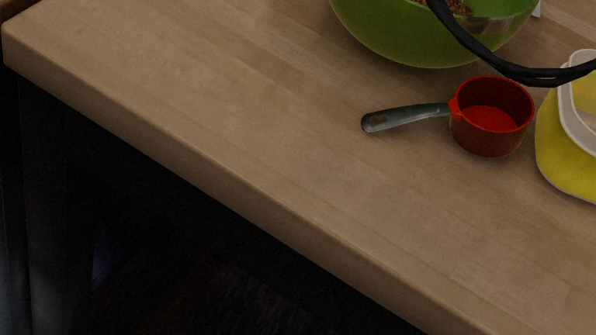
Weighing the surface at x=398, y=259 against the surface at x=395, y=107 for camera distance, the nearer is the surface at x=398, y=259.
As the crow flies, the surface at x=311, y=56 to the surface at x=385, y=112 is 85 millimeters.
The small red measuring cup at x=476, y=113 and the surface at x=496, y=167 are 51 millimeters apart.
Along the camera's viewing axis, the small red measuring cup at x=476, y=113 is 588 millimeters out.
The straight-line distance between the surface at x=424, y=169 and the surface at x=49, y=77 is 291 millimeters.
Looking through the camera, the surface at x=496, y=167 is about 565 millimeters away.
